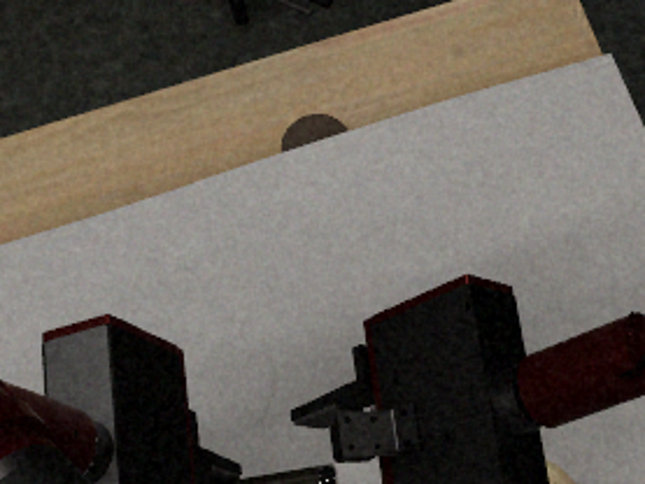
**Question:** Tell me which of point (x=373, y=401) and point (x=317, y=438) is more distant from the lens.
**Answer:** Point (x=317, y=438), by depth.

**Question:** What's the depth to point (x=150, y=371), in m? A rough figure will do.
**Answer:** Depth: 0.92m.

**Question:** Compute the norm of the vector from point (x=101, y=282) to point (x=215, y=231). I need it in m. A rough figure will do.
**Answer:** That's roughly 0.09m.

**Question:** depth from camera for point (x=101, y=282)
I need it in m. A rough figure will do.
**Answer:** That's 1.24m.

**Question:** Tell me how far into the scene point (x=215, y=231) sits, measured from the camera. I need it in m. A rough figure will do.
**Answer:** The depth is 1.25m.

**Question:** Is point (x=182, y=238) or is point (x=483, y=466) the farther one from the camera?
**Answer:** Looks like point (x=182, y=238).

